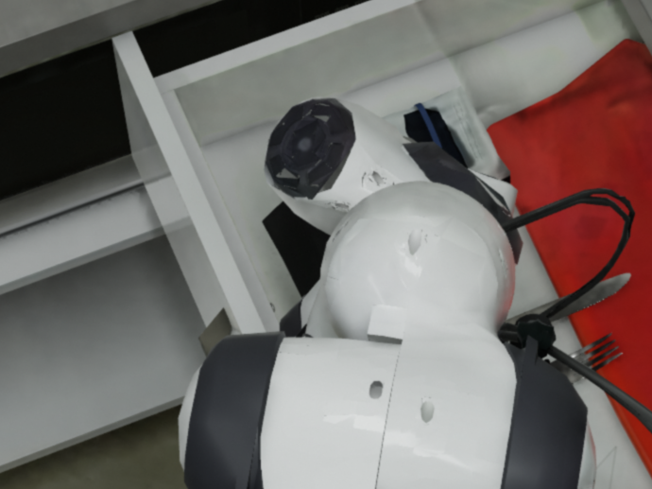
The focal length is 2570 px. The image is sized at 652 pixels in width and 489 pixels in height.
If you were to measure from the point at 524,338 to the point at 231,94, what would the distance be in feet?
2.633

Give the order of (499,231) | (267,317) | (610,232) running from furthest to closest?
(610,232) > (267,317) > (499,231)

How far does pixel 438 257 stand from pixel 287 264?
0.535 metres

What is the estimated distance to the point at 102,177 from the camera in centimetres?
237.9

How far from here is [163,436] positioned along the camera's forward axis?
2.864 metres

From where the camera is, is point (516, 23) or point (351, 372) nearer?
point (351, 372)

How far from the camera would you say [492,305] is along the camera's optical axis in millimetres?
1383

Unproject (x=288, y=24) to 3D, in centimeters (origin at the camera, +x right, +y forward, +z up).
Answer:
(-3.3, 227.9, 19.5)

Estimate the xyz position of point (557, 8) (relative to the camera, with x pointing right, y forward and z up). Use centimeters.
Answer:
(20.0, 221.7, 20.4)

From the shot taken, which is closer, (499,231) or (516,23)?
(499,231)

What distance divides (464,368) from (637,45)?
3.038ft

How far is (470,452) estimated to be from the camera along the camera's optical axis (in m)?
1.301

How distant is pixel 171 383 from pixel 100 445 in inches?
6.20

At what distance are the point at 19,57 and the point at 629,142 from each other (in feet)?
1.697

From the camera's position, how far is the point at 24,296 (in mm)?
2803

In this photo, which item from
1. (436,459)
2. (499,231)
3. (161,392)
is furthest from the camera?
(161,392)

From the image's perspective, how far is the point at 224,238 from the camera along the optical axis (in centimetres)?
197.8

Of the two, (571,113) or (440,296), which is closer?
(440,296)

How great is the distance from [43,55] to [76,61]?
0.490 ft

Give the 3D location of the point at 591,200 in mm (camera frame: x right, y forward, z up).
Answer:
(173, 1675, 28)

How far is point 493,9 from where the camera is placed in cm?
217.7

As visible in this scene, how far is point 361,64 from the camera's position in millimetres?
2167

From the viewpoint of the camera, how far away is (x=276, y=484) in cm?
130.6
